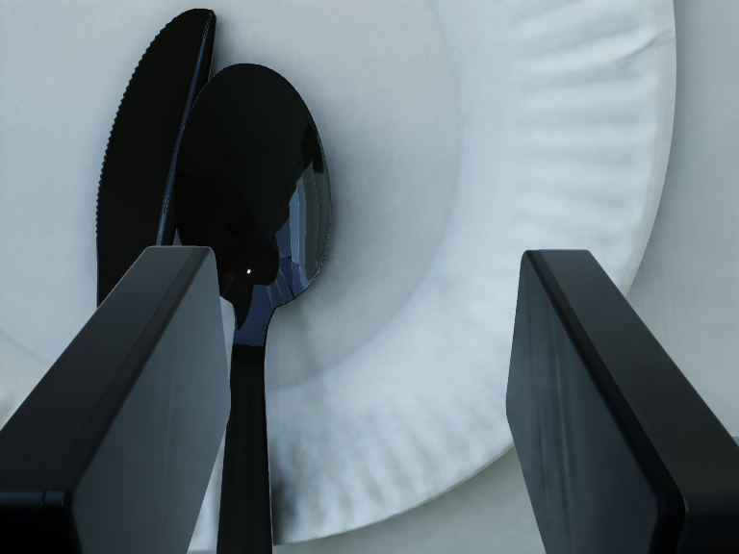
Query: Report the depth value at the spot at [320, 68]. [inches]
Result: 6 in, roughly.
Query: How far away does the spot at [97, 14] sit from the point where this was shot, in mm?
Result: It's 143 mm away.
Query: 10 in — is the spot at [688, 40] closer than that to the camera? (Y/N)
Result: Y
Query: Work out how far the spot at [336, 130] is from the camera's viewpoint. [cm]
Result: 15 cm.
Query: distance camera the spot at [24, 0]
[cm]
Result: It's roughly 14 cm from the lens.
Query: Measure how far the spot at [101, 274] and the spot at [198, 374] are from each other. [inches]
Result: 4 in or so.
